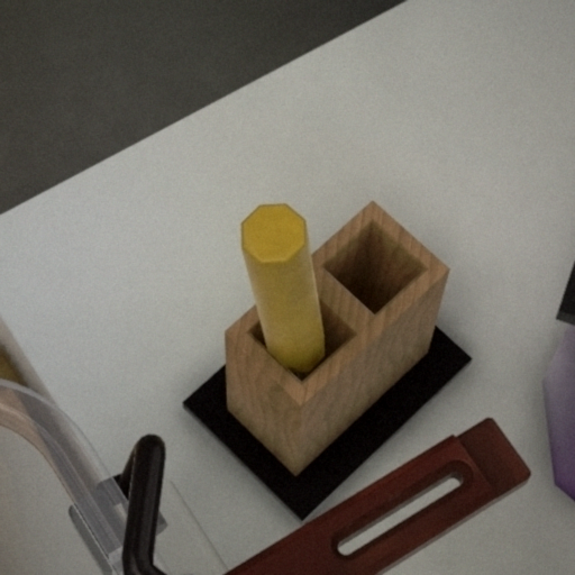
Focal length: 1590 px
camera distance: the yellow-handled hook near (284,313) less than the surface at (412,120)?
Yes.
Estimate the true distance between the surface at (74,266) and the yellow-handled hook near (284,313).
About 146 millimeters.
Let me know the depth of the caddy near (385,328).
About 460 millimeters.
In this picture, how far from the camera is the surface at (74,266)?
About 544 millimeters.
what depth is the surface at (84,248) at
About 547 millimeters.
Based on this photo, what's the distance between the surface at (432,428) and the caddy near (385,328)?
About 74 millimeters.
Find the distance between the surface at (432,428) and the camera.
About 522 millimeters.
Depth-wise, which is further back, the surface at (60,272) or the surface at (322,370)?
The surface at (60,272).
